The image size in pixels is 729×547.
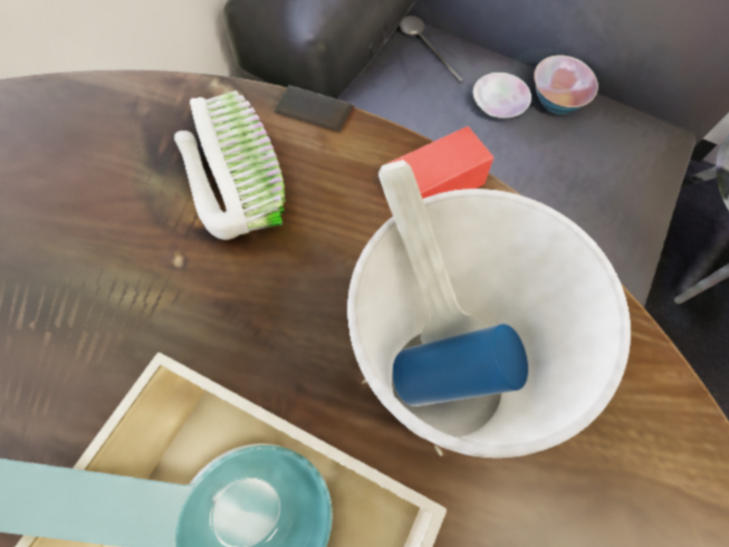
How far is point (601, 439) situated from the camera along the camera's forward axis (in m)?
0.235

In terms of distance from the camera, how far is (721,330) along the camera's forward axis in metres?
1.346

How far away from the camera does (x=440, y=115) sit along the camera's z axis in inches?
49.08

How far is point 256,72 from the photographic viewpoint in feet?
3.887

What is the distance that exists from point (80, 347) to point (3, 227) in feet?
0.321

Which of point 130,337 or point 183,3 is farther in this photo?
point 183,3

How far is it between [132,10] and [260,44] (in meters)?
0.253

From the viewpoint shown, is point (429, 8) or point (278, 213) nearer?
point (278, 213)

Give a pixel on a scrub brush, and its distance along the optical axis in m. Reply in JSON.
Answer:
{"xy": [269, 198], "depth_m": 0.285}

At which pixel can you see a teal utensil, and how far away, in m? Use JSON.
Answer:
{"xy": [224, 534], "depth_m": 0.211}

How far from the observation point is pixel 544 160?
1177mm

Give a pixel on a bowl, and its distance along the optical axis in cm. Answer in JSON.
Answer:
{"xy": [515, 96], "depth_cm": 125.6}

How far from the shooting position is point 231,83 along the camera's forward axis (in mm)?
346

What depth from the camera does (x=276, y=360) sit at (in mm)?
259

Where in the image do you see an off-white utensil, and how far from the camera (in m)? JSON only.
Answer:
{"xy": [410, 218], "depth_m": 0.146}

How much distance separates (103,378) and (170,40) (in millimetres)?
1047

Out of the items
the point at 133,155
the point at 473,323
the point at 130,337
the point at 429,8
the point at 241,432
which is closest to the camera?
the point at 473,323

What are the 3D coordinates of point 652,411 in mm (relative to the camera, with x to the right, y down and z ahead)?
(157, 75, 239)

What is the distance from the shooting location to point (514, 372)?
0.189 m

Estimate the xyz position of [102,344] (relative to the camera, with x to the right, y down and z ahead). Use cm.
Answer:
(-14.0, 3.8, 26.7)

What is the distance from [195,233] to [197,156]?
0.050 metres
